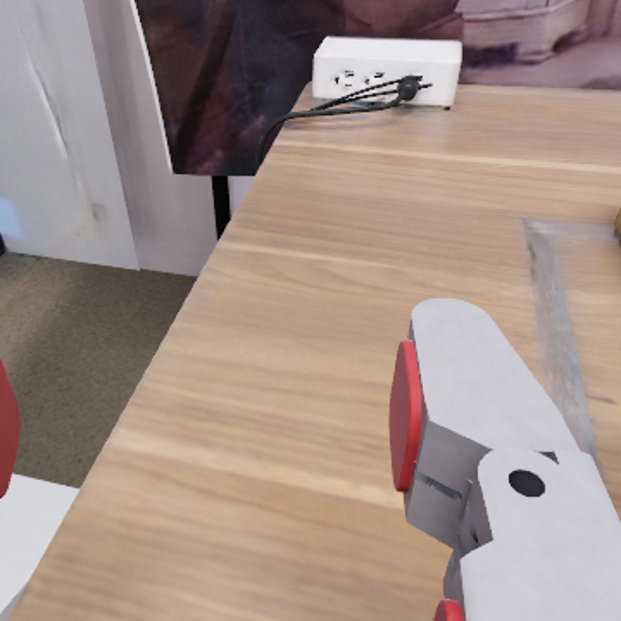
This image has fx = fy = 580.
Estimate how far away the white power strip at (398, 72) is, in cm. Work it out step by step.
True span ≈ 13.8 cm
Endpoints: (314, 70), (458, 75)
Span in pixels = √((458 - 314)² + (75 - 70)²) = 144 px
Distance from the camera = focal length · true span / span in pixels = 580 · 13.8 / 144 = 55.6 cm
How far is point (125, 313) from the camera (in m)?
1.701
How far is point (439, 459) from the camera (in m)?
0.118
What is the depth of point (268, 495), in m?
0.259
